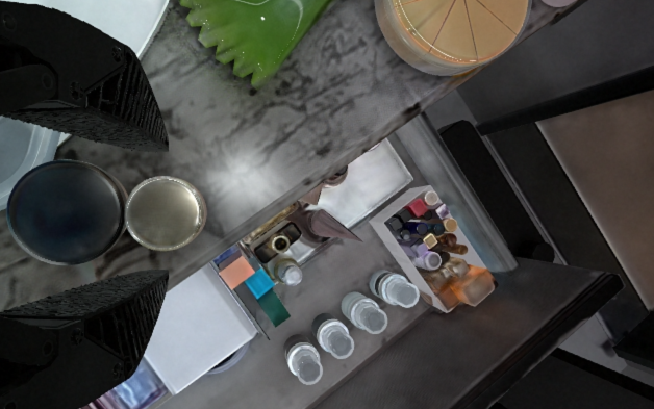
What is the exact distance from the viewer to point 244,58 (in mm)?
235

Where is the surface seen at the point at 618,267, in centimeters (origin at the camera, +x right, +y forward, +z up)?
(84.1, 131.7, -18.3)

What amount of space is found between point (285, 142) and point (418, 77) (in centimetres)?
9.0

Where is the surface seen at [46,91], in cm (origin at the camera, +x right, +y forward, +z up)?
(-6.8, 11.1, 2.8)

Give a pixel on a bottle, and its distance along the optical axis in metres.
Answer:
(319, 331), 0.596 metres

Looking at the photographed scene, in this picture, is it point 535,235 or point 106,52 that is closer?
point 106,52

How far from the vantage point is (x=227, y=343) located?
1.800ft

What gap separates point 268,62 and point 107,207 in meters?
0.11

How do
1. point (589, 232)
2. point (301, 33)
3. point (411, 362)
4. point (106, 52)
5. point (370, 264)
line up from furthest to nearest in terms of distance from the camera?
point (589, 232) → point (370, 264) → point (411, 362) → point (301, 33) → point (106, 52)

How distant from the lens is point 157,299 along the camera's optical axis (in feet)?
0.57

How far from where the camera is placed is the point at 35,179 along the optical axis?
0.19m

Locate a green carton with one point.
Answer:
[275, 308]

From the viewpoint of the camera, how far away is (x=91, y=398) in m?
0.13

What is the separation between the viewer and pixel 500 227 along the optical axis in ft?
3.02

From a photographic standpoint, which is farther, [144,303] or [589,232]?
[589,232]

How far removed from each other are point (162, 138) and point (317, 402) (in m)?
0.56

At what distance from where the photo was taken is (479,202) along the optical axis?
632 mm

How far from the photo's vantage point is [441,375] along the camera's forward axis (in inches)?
21.19
